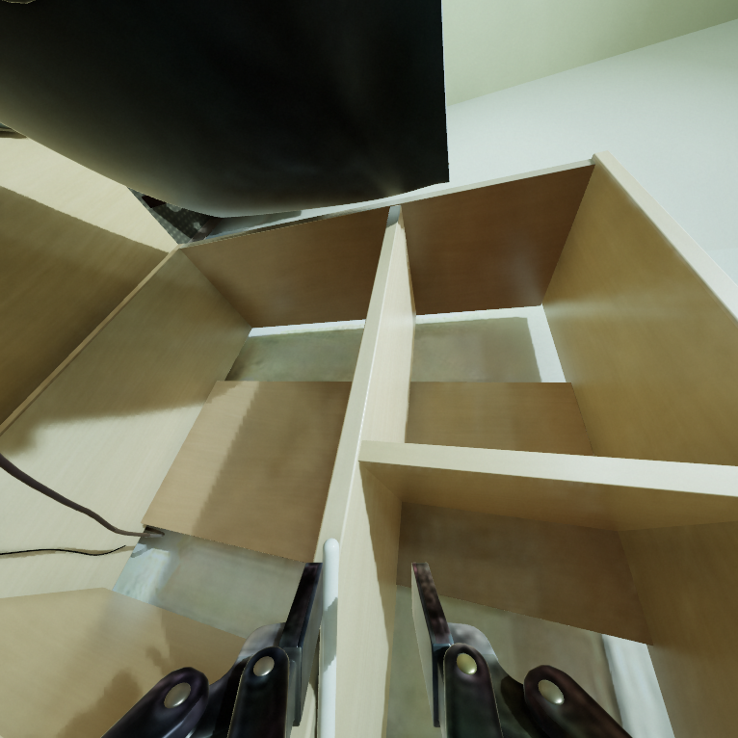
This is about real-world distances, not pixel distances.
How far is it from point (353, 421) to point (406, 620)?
335 mm

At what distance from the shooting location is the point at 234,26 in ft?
0.497

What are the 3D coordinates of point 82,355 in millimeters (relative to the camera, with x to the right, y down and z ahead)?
(-444, -21, 392)

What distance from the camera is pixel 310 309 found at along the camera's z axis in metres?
0.640

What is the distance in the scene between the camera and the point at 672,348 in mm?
224

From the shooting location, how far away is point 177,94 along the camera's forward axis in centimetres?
18.9

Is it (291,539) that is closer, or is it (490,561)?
(490,561)

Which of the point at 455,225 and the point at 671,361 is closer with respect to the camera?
the point at 671,361

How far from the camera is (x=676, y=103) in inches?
36.11

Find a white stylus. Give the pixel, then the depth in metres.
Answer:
(325, 668), 0.127 metres

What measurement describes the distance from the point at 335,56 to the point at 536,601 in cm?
53.5

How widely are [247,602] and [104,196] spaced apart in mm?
719

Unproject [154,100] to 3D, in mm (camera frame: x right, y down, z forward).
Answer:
(-164, -205, 194)

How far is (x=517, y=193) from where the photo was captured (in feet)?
1.223

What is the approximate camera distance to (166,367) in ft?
1.669

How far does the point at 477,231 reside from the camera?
1.398 ft

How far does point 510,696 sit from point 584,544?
13.75 inches

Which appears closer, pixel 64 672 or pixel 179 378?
pixel 64 672
